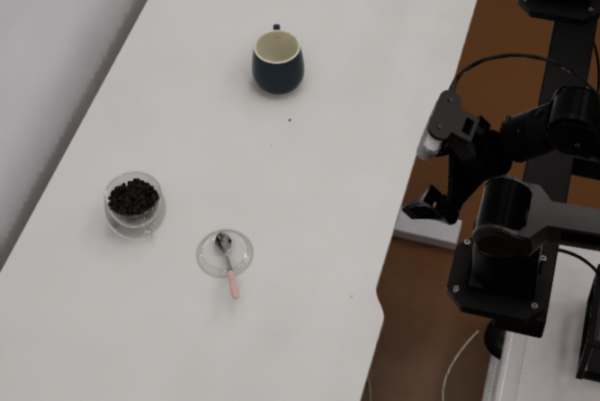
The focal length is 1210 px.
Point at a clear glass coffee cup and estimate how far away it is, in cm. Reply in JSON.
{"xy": [141, 223], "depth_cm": 188.6}
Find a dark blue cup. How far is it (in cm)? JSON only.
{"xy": [277, 67], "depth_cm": 207.2}
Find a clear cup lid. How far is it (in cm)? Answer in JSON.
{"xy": [239, 259], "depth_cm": 191.1}
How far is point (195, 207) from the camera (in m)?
1.978
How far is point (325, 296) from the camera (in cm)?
187.2
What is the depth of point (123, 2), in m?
2.340
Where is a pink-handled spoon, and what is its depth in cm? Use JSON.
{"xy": [219, 242], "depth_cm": 192.7}
